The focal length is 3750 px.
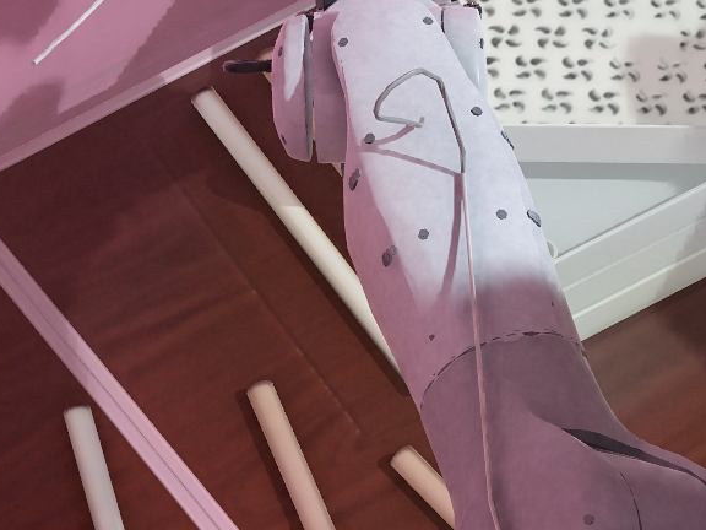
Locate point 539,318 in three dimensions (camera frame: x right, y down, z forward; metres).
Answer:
(0.086, 0.024, 1.723)

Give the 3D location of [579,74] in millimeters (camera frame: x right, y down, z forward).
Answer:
(128, -108, 2131)

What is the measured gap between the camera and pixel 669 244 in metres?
2.12

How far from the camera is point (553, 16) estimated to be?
215.6 centimetres

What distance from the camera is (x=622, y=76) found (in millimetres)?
2132

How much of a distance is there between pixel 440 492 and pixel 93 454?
19.2 cm

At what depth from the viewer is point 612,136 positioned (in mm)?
2079

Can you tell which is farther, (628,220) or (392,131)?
(628,220)

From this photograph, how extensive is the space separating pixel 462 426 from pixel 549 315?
0.07 metres

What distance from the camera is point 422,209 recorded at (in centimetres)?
174.7

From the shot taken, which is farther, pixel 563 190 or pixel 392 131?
pixel 563 190

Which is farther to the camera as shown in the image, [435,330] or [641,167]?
[641,167]

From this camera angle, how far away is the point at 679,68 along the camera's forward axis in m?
2.14

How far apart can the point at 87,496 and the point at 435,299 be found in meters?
0.39

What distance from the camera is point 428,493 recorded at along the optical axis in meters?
2.07

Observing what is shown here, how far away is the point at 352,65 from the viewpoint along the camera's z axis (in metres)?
1.80

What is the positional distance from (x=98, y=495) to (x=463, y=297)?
39.2 centimetres
